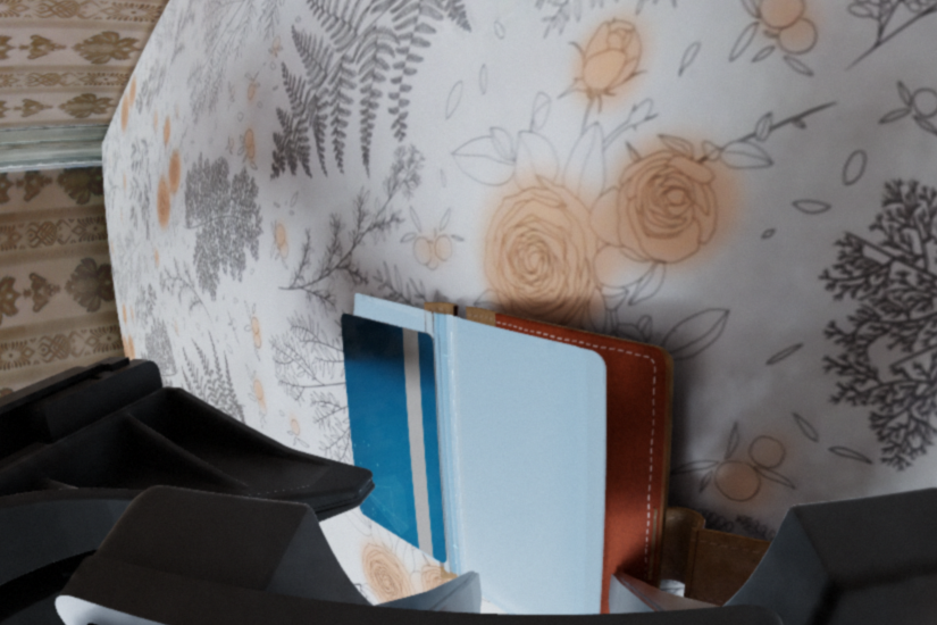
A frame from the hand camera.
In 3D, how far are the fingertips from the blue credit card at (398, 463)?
8.0 centimetres

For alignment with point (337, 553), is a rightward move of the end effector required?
no

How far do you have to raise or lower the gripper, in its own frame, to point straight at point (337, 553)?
9.5 centimetres down

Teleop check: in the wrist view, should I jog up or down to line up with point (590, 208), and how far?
9.1 centimetres up

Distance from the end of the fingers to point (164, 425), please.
13.1 centimetres

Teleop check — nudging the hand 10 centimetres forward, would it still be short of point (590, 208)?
no

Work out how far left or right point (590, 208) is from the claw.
1.1 centimetres right

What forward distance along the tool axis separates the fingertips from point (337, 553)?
9.0 centimetres

